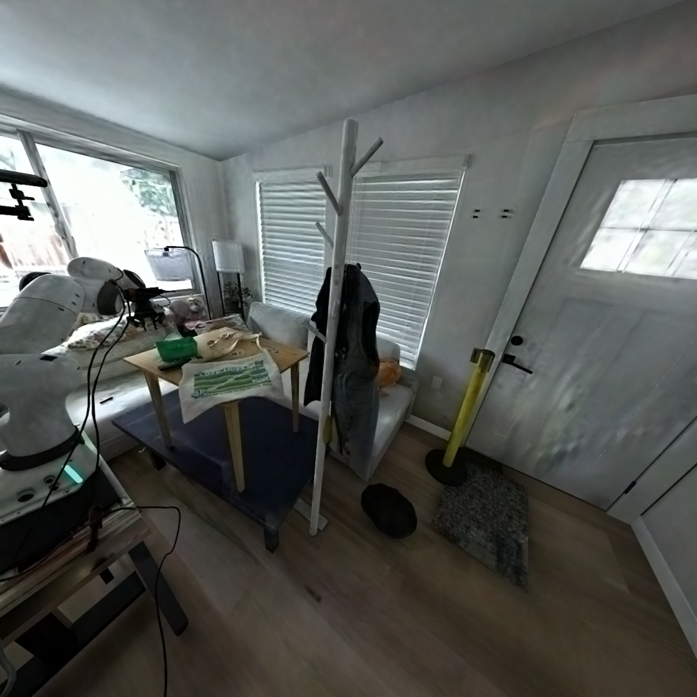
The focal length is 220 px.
How far away from the viewer does the coat stand at (341, 216) sit?
A: 63.9 cm B: 43.1 cm
Answer: A
how far apart the dark jacket at (357, 436) and the surface at (476, 572)
A: 405.2 cm B: 206.4 cm C: 105.2 cm D: 795.5 cm
Answer: C
Estimate the distance from the camera to the tote bag at (245, 374).
A: 180.3 cm B: 91.6 cm
Answer: B
What's the 3D distance the coat stand at (341, 216) to the green lunchbox at (173, 347)?
A: 653.4 cm B: 170.3 cm C: 333.6 cm D: 86.9 cm
Answer: D
Straight-line distance, the surface at (49, 319) to the tote bag at (245, 374)?
A: 92.6 cm B: 51.9 cm
Answer: B
In the actual world, the surface at (444, 367) is how far from the surface at (452, 559)?
A: 64.5 cm B: 115.7 cm
Answer: B
